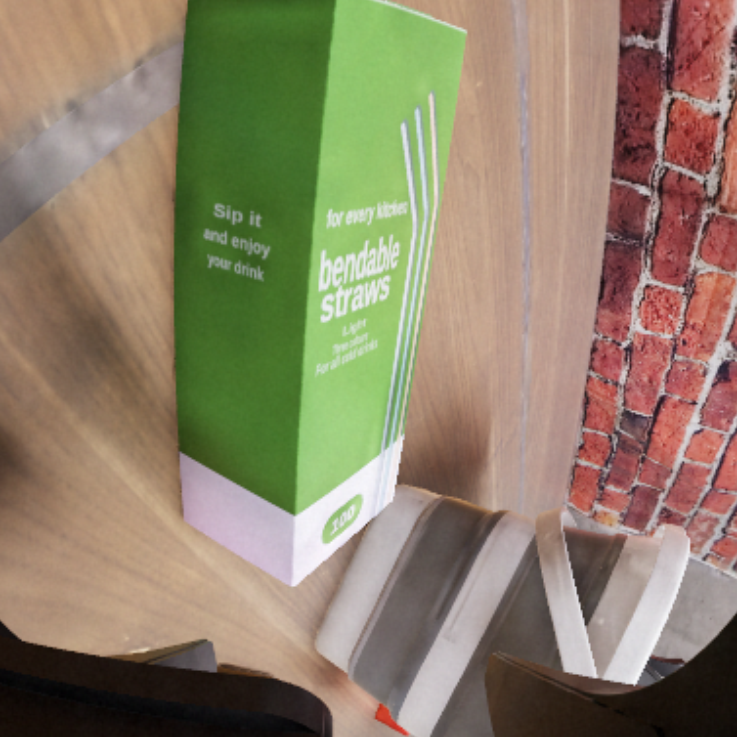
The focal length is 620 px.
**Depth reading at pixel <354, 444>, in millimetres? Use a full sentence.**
From the viewpoint of this photo, pixel <354, 444> is 224mm away.

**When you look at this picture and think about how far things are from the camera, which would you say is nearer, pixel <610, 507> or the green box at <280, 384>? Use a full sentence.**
Of the green box at <280, 384> and pixel <610, 507>, the one nearer the lens is the green box at <280, 384>.

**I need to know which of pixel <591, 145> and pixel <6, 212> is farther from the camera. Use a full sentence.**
Comparing pixel <6, 212> and pixel <591, 145>, the more distant object is pixel <591, 145>.

